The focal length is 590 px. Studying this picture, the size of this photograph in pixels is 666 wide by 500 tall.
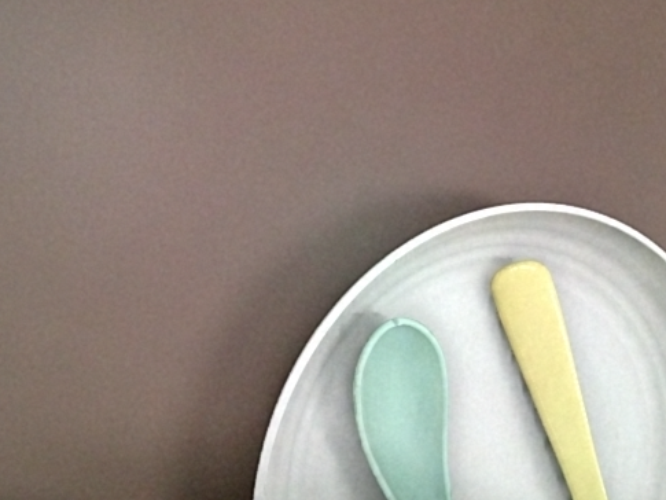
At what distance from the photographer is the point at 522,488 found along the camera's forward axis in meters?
0.224

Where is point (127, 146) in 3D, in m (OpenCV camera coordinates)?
(-0.062, -0.031, 0.180)

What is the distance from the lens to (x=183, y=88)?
0.185 metres

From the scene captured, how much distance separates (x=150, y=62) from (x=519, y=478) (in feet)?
0.650

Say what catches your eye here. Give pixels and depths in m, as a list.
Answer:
- light green spoon (397, 388): 0.204 m

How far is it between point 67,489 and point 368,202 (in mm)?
131

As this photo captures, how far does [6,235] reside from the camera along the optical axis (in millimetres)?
170

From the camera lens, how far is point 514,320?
0.213 m

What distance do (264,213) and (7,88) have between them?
8.1 cm

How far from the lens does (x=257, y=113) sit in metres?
0.193

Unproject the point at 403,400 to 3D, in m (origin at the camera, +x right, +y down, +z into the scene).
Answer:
(0.025, 0.053, 0.206)

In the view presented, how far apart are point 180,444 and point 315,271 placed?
0.231 feet

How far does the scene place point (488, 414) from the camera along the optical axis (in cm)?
21.9

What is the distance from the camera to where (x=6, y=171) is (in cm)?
16.9

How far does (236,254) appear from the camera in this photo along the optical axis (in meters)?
0.193
